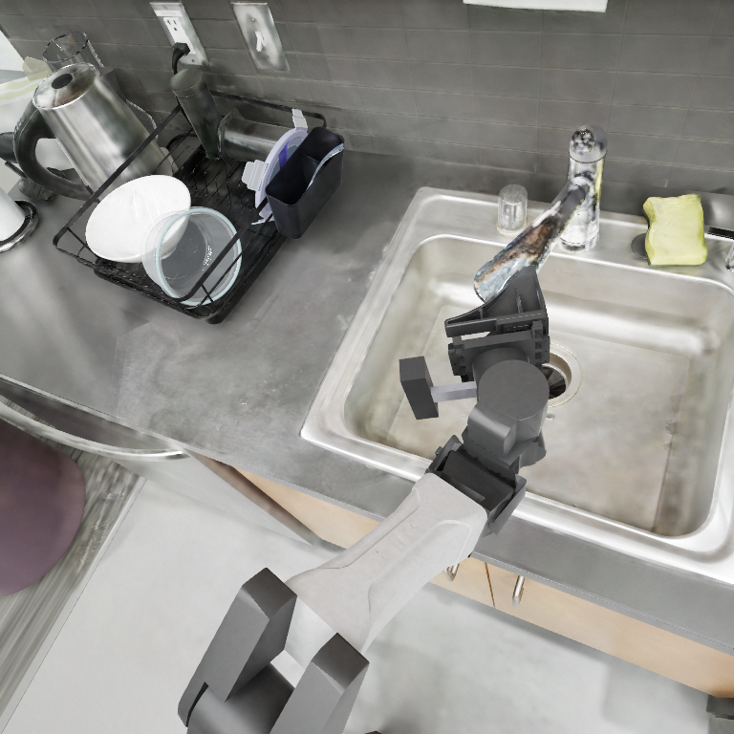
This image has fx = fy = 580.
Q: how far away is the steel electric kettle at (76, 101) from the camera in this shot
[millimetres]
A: Along the camera's viewing axis, the steel electric kettle at (76, 101) is 918mm out.
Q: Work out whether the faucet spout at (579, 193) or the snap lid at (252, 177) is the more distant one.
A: Between the faucet spout at (579, 193) and the snap lid at (252, 177), the more distant from the lens is the snap lid.
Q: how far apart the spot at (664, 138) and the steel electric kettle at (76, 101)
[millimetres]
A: The Euclidean distance from the spot at (664, 138) to the steel electric kettle at (76, 101) measures 892mm.
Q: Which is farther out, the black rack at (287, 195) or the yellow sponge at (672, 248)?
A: For the black rack at (287, 195) versus the yellow sponge at (672, 248), the deeper object is the black rack.
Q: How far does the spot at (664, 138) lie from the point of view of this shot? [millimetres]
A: Relative to the camera, the spot at (664, 138) sits at a depth of 809mm.
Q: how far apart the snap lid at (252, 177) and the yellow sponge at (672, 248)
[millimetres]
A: Measured in 3D, the distance from the snap lid at (252, 177) to the yellow sponge at (672, 248) is 595mm.
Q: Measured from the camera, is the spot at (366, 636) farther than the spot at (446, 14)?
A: No.
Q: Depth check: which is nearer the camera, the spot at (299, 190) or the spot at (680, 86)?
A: Of the spot at (299, 190) and the spot at (680, 86), nearest the camera position is the spot at (680, 86).
